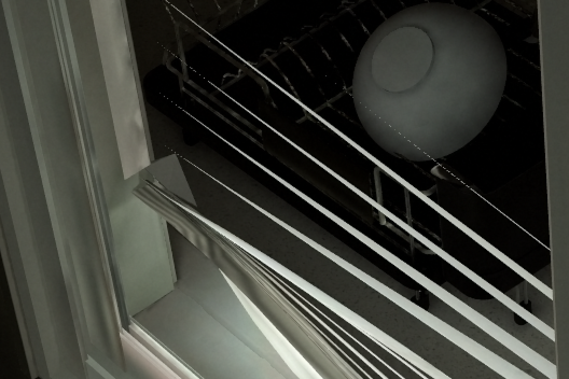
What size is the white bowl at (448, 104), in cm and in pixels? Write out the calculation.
Actual span ≈ 15.3 cm
Edges: (370, 137), (487, 21)
Span in pixels = sqrt((487 - 370)^2 + (137 - 21)^2) = 165 px
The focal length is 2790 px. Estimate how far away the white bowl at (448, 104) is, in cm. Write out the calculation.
Depth = focal length * actual span / span in pixels = 2790 * 15.3 / 165 = 258.7 cm
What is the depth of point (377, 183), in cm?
251.1
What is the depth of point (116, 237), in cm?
231.5
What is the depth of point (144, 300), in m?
2.380
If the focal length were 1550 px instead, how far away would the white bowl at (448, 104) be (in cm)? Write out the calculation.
Depth = focal length * actual span / span in pixels = 1550 * 15.3 / 165 = 143.7 cm
